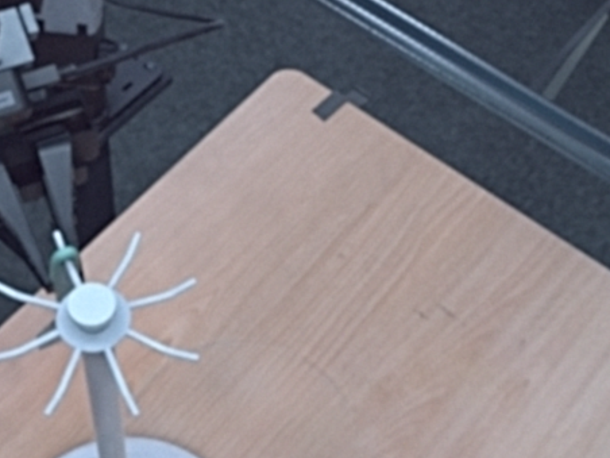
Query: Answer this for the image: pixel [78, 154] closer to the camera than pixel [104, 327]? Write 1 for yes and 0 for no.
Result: 0
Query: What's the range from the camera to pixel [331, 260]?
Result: Approx. 108.6 cm.
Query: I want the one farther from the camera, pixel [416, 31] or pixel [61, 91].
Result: Pixel [416, 31].
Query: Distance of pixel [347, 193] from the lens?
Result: Approx. 113.3 cm.
